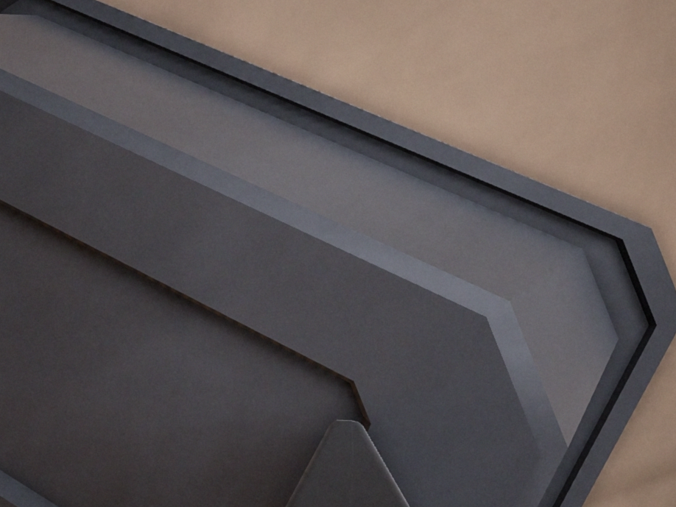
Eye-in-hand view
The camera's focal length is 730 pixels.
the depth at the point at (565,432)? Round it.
11 centimetres

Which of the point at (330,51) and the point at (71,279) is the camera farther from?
the point at (330,51)

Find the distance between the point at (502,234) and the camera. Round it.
14 centimetres

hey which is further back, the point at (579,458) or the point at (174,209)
the point at (579,458)

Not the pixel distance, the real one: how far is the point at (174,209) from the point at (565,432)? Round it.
7 centimetres

